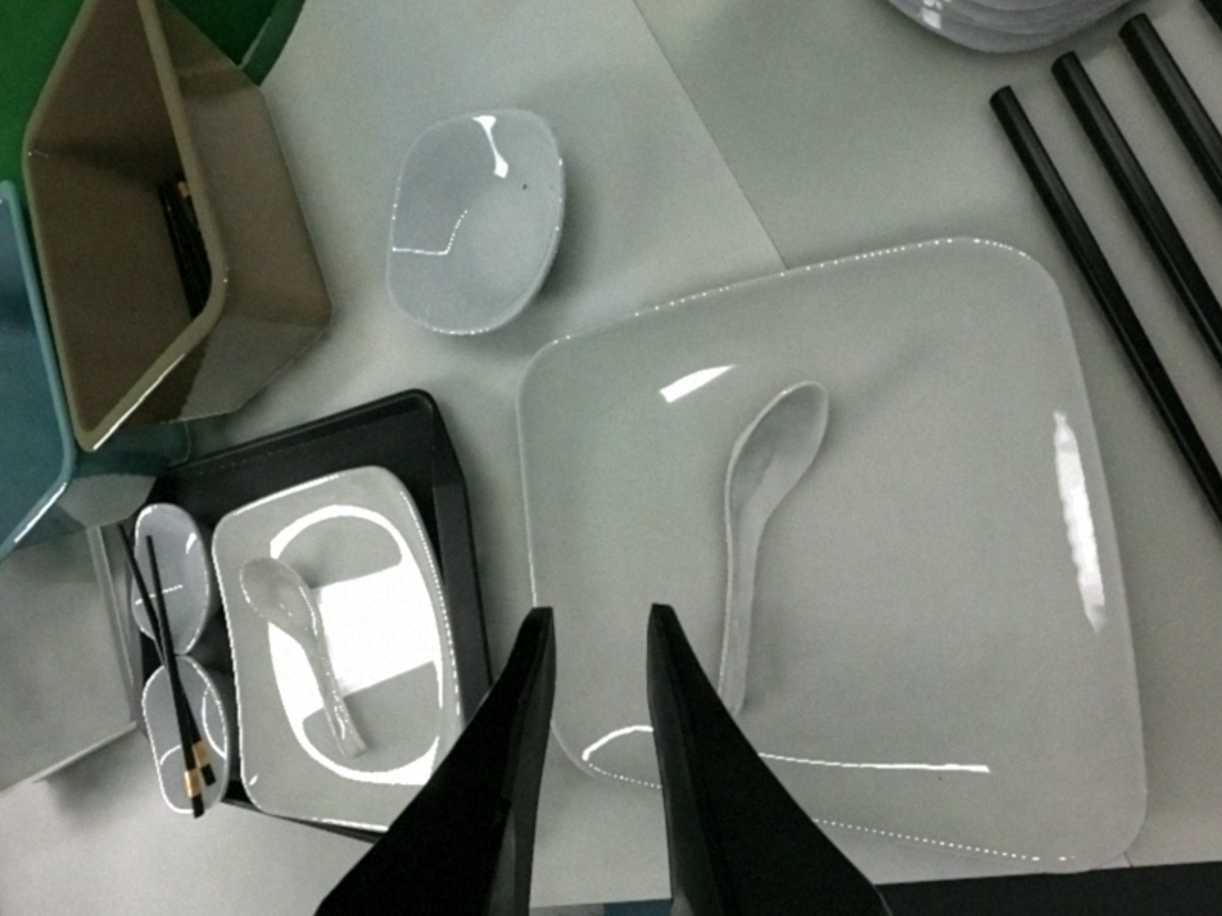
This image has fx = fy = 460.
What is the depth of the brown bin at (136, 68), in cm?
39.0
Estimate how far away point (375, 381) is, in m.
0.339
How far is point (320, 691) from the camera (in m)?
0.323
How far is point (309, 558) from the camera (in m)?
0.353
